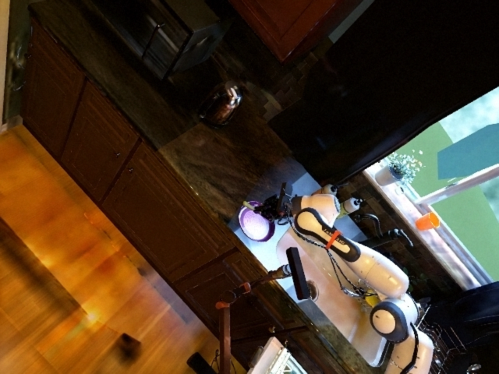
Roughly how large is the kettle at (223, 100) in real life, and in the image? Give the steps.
Real size ≈ 23.4 cm
Endpoints: (205, 124), (237, 84)
Size in pixels = √((237 − 205)² + (124 − 84)²) = 51 px
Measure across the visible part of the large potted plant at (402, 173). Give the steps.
Real size ≈ 12.5 cm
Endpoints: (388, 162), (410, 180)
Size in pixels = √((410 − 388)² + (180 − 162)²) = 28 px
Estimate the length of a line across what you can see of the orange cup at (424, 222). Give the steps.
Real size ≈ 10.7 cm
Endpoints: (415, 225), (438, 218)
Size in pixels = √((438 − 415)² + (225 − 218)²) = 24 px
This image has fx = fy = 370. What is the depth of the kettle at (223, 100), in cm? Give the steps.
Depth = focal length × real size / size in pixels = 370 × 23.4 / 51 = 169.8 cm
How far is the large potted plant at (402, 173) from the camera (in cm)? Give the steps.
Depth = focal length × real size / size in pixels = 370 × 12.5 / 28 = 165.2 cm
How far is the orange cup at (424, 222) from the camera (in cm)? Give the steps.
Depth = focal length × real size / size in pixels = 370 × 10.7 / 24 = 165.0 cm
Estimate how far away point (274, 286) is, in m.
1.53
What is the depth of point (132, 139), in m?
1.54
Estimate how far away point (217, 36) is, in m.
1.66
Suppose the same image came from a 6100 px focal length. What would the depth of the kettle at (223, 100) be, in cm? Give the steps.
Depth = focal length × real size / size in pixels = 6100 × 23.4 / 51 = 2798.8 cm
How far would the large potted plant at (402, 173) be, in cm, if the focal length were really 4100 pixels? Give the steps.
Depth = focal length × real size / size in pixels = 4100 × 12.5 / 28 = 1830.4 cm
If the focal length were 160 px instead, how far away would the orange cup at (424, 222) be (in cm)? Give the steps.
Depth = focal length × real size / size in pixels = 160 × 10.7 / 24 = 71.3 cm
